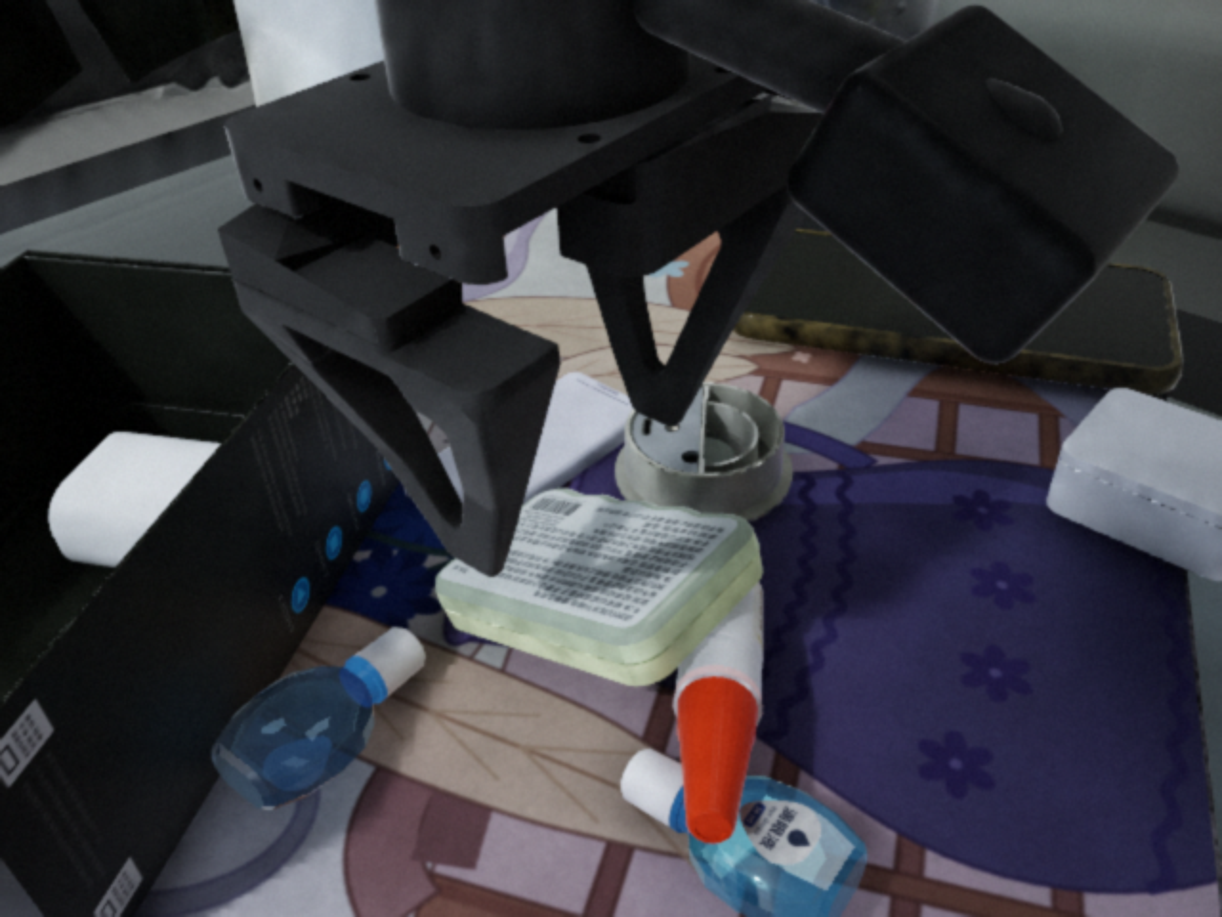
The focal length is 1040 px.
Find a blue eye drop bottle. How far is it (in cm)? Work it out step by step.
Location: (327, 730)
Opposite edges: (271, 684), (335, 775)
Size in pixels = √((335 − 271)² + (775 − 684)²) = 111 px
Real size ≈ 2.8 cm
Distance = focal length × real size ÷ size in pixels = 1040 × 2.8 ÷ 111 = 26.2 cm
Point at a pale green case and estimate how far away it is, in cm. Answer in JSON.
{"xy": [638, 606], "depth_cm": 24.1}
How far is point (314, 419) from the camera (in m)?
0.281
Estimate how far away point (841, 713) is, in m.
0.263
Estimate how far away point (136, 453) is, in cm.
31.0
